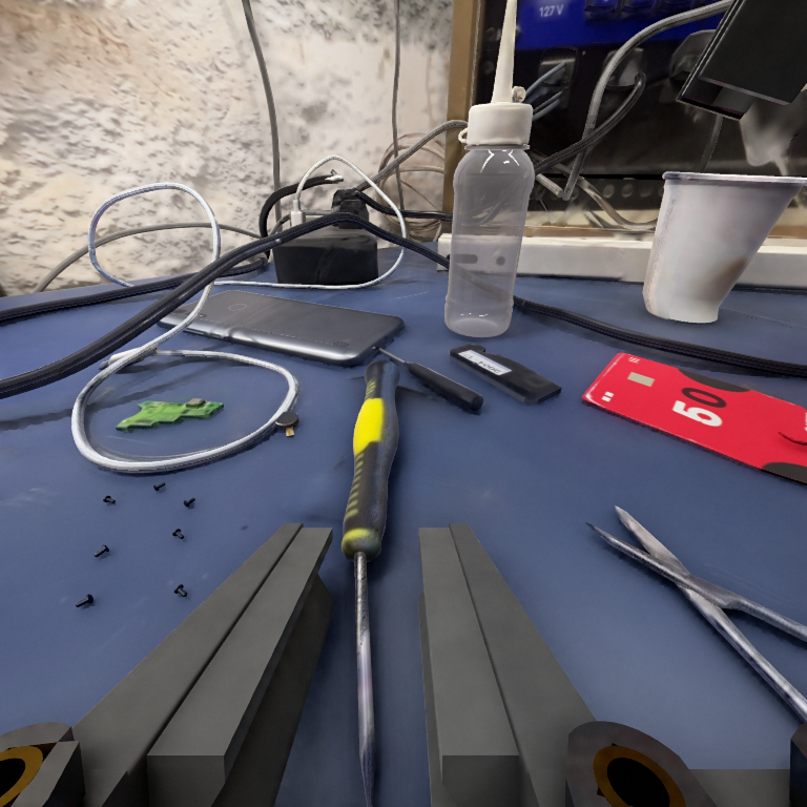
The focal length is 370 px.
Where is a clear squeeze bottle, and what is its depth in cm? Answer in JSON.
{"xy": [495, 228], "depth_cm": 19.9}
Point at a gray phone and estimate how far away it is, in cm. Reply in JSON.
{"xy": [244, 321], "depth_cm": 23.8}
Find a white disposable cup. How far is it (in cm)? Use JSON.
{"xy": [686, 284], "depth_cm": 25.1}
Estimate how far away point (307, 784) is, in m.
0.068
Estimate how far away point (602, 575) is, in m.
0.102
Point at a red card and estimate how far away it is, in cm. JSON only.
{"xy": [695, 405], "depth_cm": 16.6}
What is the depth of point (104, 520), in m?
0.116
